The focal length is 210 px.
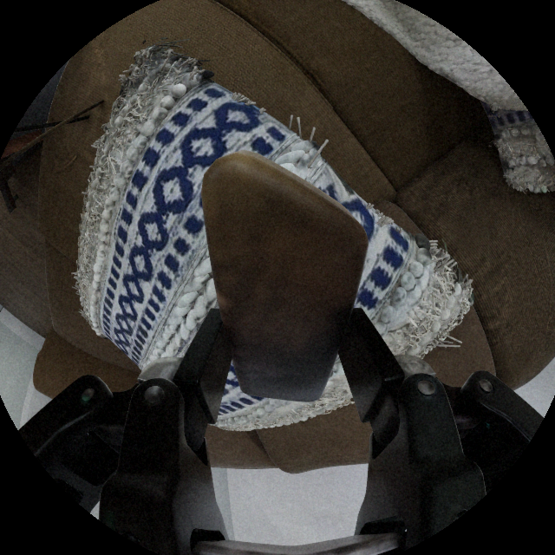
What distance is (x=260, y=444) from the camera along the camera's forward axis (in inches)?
15.91

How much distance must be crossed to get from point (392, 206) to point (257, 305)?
1.082ft

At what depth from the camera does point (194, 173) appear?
0.136 metres

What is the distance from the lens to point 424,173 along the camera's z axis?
273 millimetres

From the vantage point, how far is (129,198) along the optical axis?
0.487 feet

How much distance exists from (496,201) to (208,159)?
394 millimetres

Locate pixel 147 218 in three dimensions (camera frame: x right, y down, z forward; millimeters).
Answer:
(-114, -51, 153)

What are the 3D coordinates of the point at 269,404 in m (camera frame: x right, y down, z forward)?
(-0.010, 0.153, 0.219)

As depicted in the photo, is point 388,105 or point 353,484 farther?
point 353,484

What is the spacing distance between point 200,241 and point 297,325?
116mm

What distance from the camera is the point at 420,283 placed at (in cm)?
15.3

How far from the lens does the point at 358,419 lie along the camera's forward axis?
0.853 ft

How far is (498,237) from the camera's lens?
174mm

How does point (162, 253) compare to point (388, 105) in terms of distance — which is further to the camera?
point (388, 105)

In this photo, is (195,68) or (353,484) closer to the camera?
(195,68)

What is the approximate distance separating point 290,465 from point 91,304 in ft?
1.714

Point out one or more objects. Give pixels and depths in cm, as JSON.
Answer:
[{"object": "dark flat slab", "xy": [263, 246], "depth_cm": 4.7}]

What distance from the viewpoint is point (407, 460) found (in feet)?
0.066
